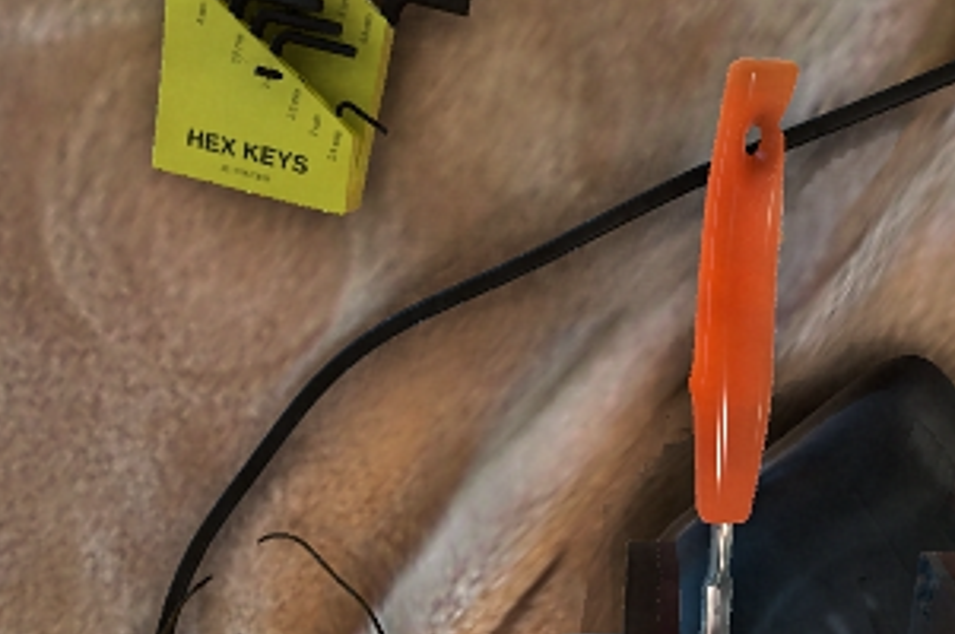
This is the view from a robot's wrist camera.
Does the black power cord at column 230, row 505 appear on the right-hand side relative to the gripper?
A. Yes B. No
B

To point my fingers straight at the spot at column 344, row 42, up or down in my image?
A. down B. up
B

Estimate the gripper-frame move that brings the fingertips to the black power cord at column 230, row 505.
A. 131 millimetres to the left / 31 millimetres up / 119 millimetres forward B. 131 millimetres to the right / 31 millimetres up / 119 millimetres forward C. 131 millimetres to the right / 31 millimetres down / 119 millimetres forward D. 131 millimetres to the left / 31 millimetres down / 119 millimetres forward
D

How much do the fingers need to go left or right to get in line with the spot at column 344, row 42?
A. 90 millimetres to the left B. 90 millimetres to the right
A

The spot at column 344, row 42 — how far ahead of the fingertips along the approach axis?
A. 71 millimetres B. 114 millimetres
B

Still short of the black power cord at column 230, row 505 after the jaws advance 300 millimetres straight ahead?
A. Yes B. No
B

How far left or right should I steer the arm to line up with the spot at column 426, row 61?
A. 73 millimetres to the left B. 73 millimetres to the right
A

